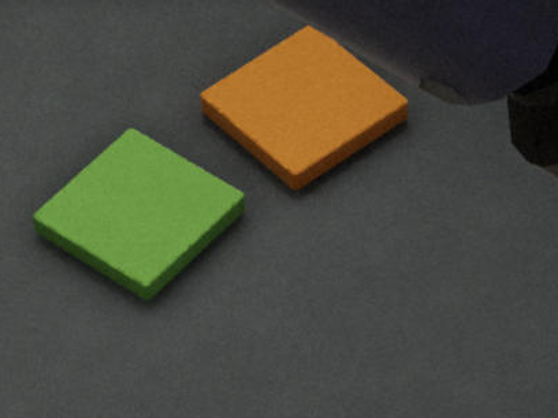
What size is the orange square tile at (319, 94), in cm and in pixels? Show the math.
Real size: about 2.7 cm
Opposite edges: (242, 146), (365, 65)
Apparent size = sqrt((365 - 242)^2 + (146 - 65)^2) = 147 px
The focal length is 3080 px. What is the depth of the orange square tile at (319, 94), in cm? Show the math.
Depth = focal length * real size / apparent size = 3080 * 2.7 / 147 = 56.6 cm
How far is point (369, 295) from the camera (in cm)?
51.7
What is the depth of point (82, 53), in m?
0.56
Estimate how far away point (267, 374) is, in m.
0.51
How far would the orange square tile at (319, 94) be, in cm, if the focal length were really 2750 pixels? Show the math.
Depth = focal length * real size / apparent size = 2750 * 2.7 / 147 = 50.5 cm
